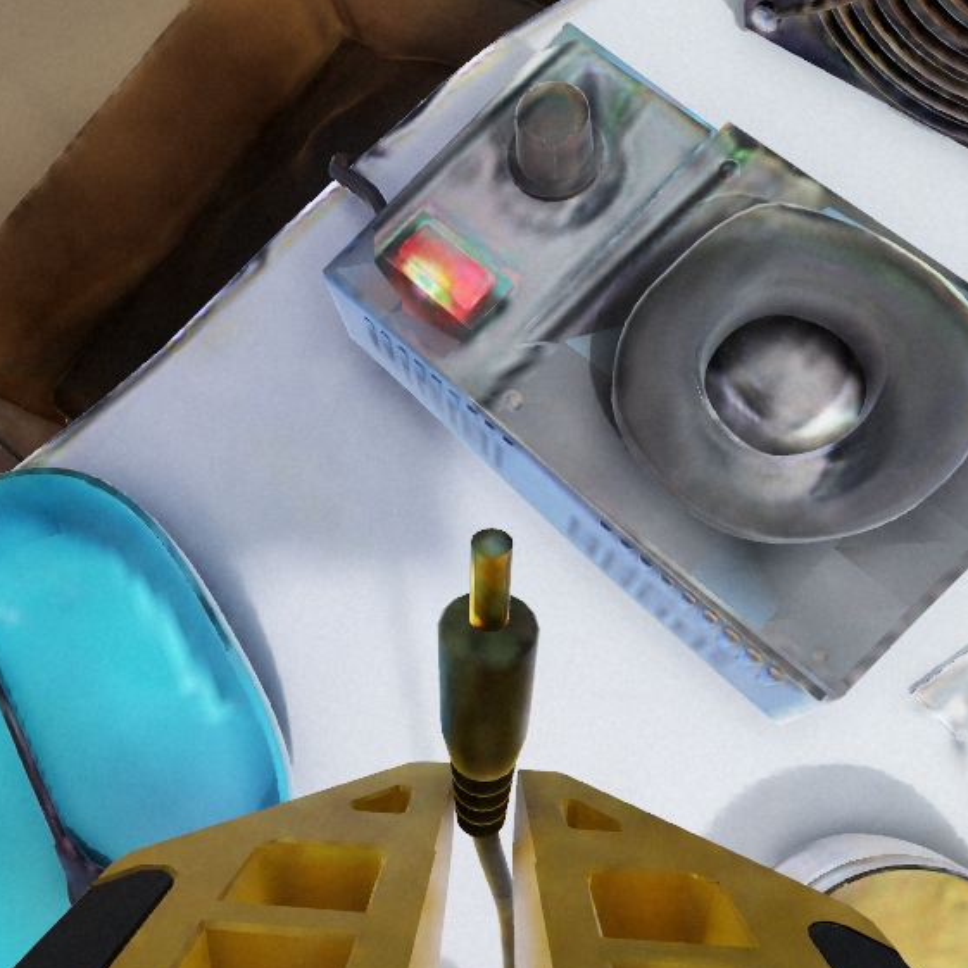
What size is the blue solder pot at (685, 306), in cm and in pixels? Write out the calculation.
Physical span ≈ 15.0 cm
Edge pixels: (474, 116), (962, 576)
Span in pixels = √((962 - 474)² + (576 - 116)²) = 671 px
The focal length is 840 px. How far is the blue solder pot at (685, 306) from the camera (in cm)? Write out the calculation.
Depth = focal length × physical span / span in pixels = 840 × 15.0 / 671 = 18.8 cm
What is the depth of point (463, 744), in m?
0.077
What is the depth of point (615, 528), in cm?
18.3
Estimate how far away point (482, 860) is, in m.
0.096
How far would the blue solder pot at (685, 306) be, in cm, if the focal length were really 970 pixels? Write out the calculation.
Depth = focal length × physical span / span in pixels = 970 × 15.0 / 671 = 21.7 cm
